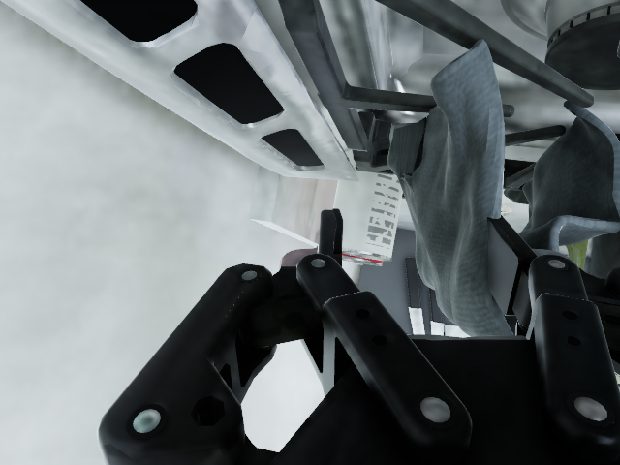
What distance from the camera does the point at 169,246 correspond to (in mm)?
278

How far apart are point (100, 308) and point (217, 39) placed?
14.8 cm

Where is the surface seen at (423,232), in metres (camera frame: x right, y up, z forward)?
(0.056, 0.000, 0.212)

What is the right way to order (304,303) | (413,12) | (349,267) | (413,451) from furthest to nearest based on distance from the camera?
(349,267) → (413,12) → (304,303) → (413,451)

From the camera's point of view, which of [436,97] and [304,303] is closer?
[304,303]

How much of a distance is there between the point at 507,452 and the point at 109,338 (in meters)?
0.22

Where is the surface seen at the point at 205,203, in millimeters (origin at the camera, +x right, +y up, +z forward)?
(-74, 20, 314)

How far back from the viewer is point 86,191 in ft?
0.68

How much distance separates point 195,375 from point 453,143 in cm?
12.9

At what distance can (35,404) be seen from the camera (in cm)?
19.8

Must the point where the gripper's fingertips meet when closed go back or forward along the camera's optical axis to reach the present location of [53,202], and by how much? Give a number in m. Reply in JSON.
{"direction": "forward", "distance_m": 0.022}

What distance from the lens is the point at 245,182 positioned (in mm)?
371

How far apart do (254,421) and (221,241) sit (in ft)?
0.84

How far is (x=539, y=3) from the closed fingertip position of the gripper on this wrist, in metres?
0.15

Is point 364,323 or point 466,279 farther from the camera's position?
point 466,279

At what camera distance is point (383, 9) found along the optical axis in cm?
26.3

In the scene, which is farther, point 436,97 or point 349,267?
point 349,267

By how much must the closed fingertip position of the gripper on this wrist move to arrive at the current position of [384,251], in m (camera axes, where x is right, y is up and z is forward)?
(0.040, -0.021, 0.284)

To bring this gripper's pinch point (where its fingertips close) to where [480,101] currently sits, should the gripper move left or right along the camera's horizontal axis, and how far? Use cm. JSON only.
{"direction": "right", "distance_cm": 2.2}

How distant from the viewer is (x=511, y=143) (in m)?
0.25

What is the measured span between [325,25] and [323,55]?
0.041 feet

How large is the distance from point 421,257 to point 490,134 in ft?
0.40

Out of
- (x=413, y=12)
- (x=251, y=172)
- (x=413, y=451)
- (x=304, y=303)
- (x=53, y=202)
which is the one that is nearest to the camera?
(x=413, y=451)

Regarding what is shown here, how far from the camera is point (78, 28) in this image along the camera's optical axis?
13.6cm

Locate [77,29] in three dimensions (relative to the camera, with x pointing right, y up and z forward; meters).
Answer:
(-0.071, 0.062, 0.136)

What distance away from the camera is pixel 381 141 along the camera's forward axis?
1.142ft

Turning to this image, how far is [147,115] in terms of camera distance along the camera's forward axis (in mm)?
239
